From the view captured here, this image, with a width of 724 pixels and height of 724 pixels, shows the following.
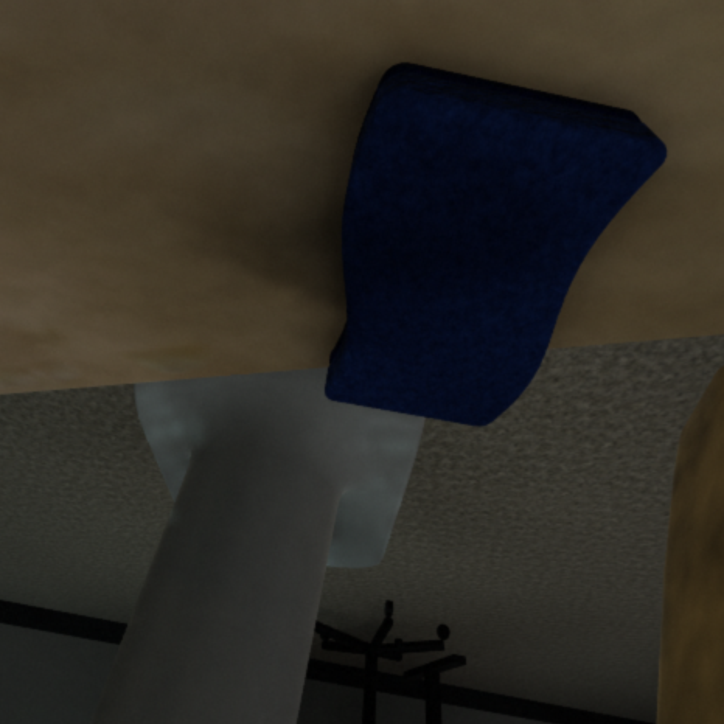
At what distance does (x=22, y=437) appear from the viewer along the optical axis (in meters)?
1.20

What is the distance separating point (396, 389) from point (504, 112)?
0.10 m

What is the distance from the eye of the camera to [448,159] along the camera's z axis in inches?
4.04

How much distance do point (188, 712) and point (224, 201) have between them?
375 mm

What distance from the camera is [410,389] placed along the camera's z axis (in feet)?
0.55

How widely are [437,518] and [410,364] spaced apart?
1.29m

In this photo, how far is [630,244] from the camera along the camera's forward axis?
141 mm

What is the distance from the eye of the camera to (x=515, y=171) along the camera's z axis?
0.341 feet

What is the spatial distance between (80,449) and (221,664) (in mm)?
1073

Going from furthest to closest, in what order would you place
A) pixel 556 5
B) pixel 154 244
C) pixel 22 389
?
pixel 22 389, pixel 154 244, pixel 556 5

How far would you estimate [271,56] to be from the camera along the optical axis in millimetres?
107

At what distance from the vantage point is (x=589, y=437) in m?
1.01

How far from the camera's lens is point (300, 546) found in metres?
0.45

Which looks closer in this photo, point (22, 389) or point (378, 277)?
point (378, 277)

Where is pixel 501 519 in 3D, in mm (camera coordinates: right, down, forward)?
(381, 422, 1333)

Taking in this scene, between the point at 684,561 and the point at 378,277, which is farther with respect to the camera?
the point at 378,277

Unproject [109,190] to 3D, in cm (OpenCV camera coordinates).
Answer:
(-8.0, -5.5, 13.8)
